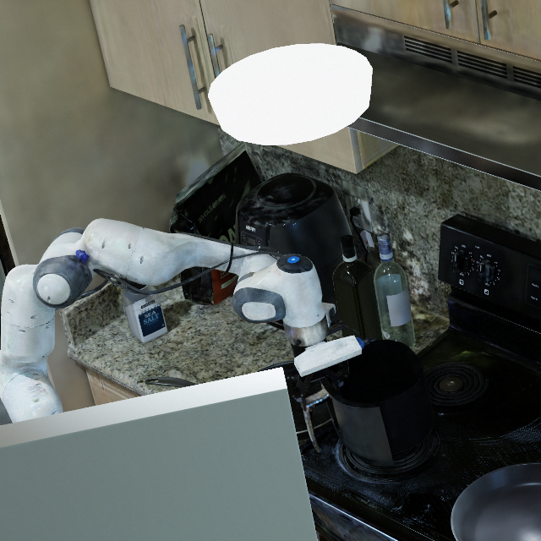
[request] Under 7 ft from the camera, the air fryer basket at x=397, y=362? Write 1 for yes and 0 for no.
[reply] 0
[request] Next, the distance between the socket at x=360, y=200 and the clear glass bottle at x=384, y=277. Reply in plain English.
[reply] About 0.9 ft, straight-line.
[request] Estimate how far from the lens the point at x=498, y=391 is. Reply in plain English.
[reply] Looks like 12.7 ft.
